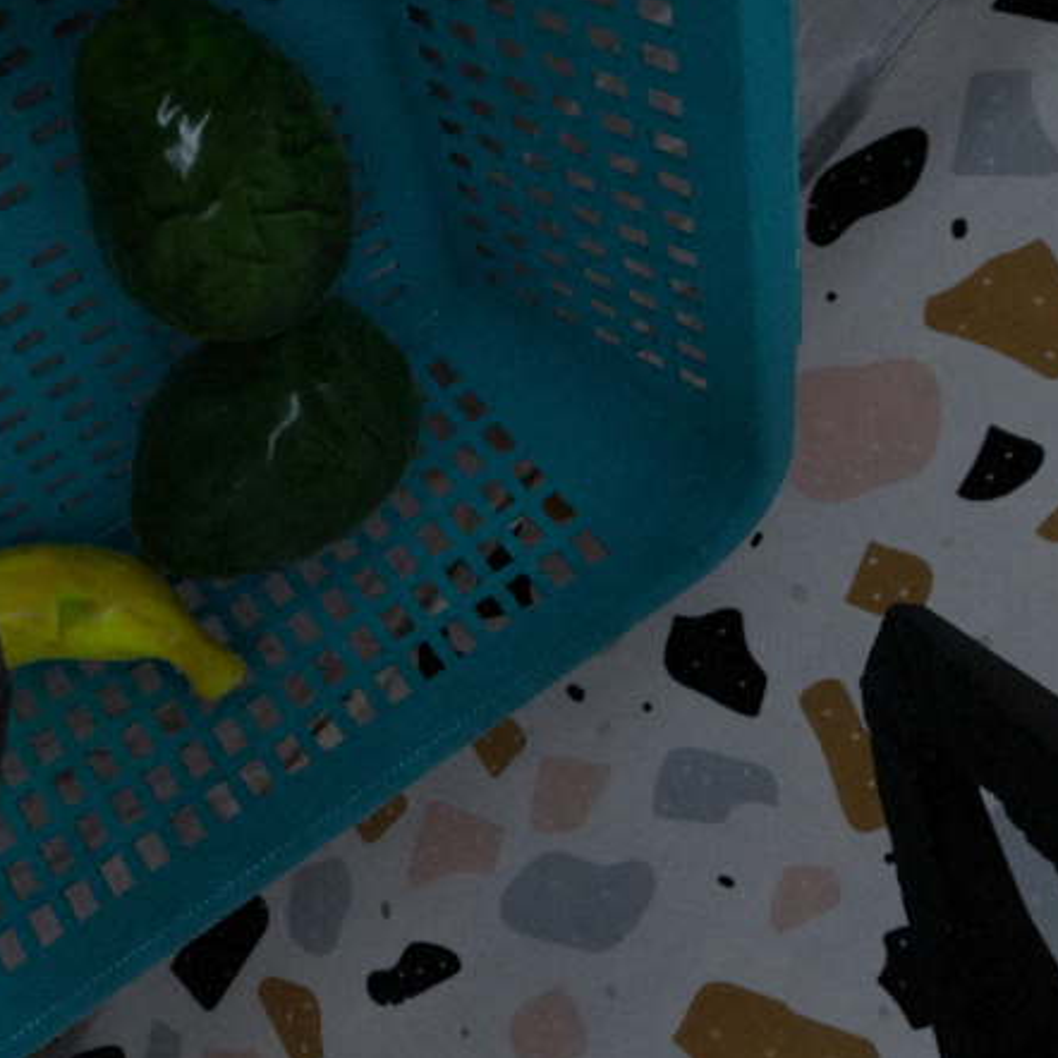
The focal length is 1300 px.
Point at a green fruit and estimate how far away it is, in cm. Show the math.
Location: (185, 199)
Opposite edges: (81, 189), (341, 136)
Apparent span = √((341 - 81)² + (189 - 136)²) = 265 px
Real span ≈ 5.5 cm
Depth = focal length · real span / apparent span = 1300 · 5.5 / 265 = 27.0 cm
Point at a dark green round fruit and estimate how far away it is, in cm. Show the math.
Location: (242, 494)
Opposite edges: (129, 490), (420, 396)
Apparent span = √((420 - 129)² + (490 - 396)²) = 306 px
Real span ≈ 7.7 cm
Depth = focal length · real span / apparent span = 1300 · 7.7 / 306 = 32.7 cm
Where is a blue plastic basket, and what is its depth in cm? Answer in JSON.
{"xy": [594, 441], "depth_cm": 35.5}
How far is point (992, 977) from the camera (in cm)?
13.0
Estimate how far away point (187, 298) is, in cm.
27.1
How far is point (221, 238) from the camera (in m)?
0.26
